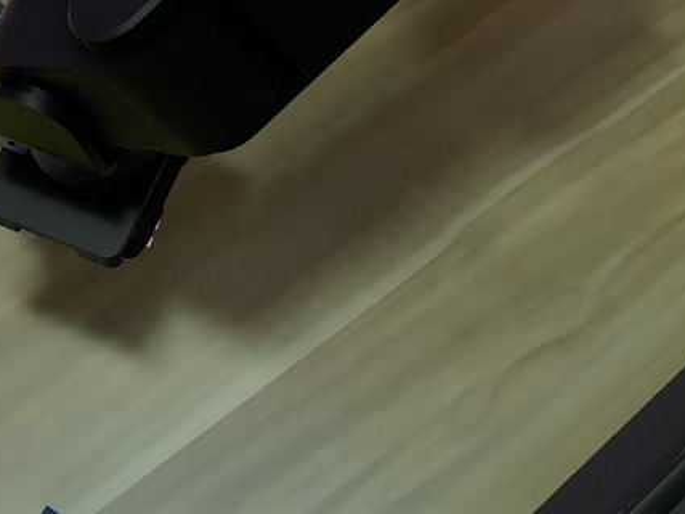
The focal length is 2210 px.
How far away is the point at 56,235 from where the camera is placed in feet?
2.987

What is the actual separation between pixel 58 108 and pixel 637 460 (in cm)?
39.0

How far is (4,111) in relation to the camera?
2.749 feet

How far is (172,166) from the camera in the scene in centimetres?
94.3

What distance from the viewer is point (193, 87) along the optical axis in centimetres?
79.2

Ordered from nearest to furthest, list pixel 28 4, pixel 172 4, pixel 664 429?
pixel 664 429 → pixel 172 4 → pixel 28 4

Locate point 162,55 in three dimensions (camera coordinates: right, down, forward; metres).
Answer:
(-0.063, -0.071, 0.778)

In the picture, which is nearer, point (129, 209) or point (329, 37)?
point (329, 37)

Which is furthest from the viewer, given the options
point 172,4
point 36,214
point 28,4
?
point 36,214

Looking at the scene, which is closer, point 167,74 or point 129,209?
point 167,74

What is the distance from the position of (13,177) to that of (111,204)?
43 mm

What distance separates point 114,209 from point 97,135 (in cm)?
7.2

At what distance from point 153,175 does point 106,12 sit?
147 mm

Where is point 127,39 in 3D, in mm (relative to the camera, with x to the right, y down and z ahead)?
(-75, -76, 777)

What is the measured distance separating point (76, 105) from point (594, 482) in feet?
1.245

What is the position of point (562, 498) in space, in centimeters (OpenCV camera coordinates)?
(5.0, 5.5, 50.0)

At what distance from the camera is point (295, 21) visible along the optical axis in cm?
79.6

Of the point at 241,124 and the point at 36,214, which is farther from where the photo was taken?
the point at 36,214

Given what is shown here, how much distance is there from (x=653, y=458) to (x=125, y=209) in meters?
0.460

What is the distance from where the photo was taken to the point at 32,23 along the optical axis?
822mm

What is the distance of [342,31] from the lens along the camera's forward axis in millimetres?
808

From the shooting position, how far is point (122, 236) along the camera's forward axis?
910 mm

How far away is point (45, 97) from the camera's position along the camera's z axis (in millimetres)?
826
